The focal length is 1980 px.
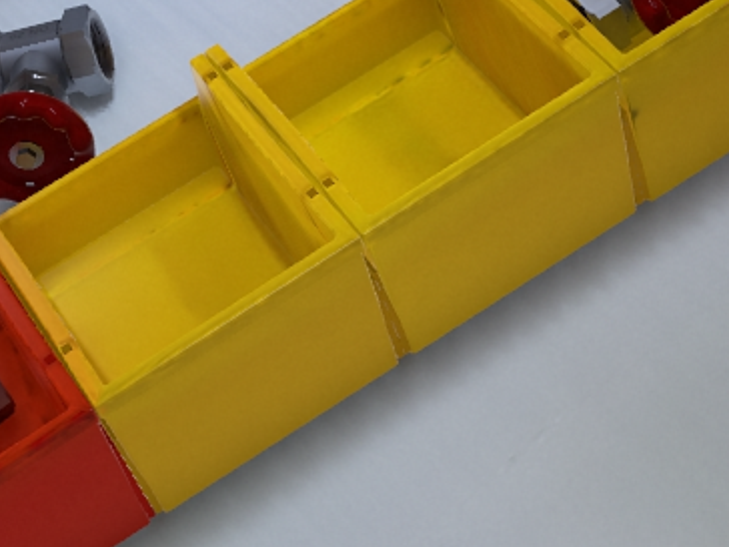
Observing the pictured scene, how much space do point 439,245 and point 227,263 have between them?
12.5cm

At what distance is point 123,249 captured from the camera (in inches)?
35.04

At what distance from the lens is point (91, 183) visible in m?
0.88

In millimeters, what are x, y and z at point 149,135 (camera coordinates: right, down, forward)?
(-96, -62, 878)

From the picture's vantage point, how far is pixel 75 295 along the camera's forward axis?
88.0 cm

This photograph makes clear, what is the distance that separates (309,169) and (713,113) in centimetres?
17.3

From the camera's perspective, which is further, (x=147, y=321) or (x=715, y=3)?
(x=147, y=321)

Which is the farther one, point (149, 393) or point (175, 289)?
point (175, 289)

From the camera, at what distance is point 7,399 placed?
824 mm

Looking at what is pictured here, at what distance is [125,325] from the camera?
86.1cm

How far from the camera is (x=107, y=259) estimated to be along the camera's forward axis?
2.916ft

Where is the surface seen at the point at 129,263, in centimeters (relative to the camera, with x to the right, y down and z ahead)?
(-10.5, -0.4, 88.4)

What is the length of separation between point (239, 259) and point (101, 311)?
0.07 metres

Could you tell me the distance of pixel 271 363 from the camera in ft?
2.54

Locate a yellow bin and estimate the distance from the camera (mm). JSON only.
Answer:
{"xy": [479, 93], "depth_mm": 894}

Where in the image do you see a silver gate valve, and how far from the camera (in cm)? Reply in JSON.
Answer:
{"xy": [37, 67], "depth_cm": 93.8}

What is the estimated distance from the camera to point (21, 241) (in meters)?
0.88

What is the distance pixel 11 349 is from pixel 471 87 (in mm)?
238

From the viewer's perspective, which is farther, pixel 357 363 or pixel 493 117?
pixel 493 117
